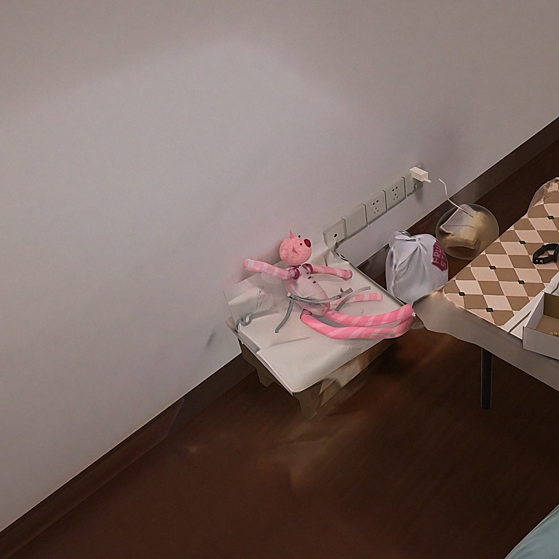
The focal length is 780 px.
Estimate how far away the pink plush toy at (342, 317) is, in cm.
223.7
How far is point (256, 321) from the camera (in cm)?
223.3
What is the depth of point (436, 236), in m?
2.64
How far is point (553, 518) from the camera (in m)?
1.33
